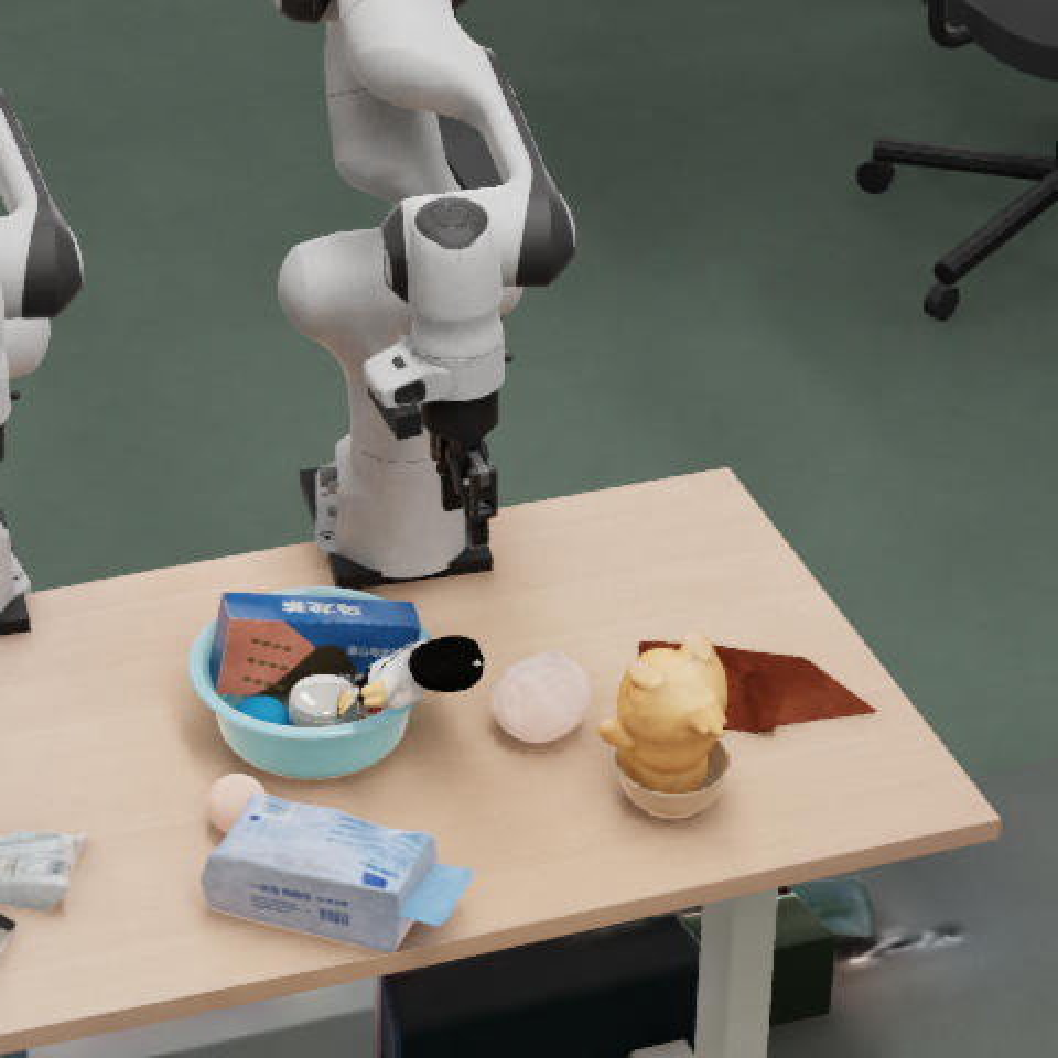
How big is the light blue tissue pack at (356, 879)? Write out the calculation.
Physical span ≈ 23.6 cm
Opposite edges: (216, 846), (455, 903)
Apparent span = √((455 − 216)² + (903 − 846)²) = 246 px
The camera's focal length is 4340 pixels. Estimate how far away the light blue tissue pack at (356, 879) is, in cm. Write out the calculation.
Distance from the camera = focal length × physical span / apparent span = 4340 × 23.6 / 246 = 416.4 cm
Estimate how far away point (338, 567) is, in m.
4.63
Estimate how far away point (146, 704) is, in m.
4.47
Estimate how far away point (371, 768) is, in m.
4.39
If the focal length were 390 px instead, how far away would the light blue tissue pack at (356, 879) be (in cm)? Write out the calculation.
Distance from the camera = focal length × physical span / apparent span = 390 × 23.6 / 246 = 37.4 cm
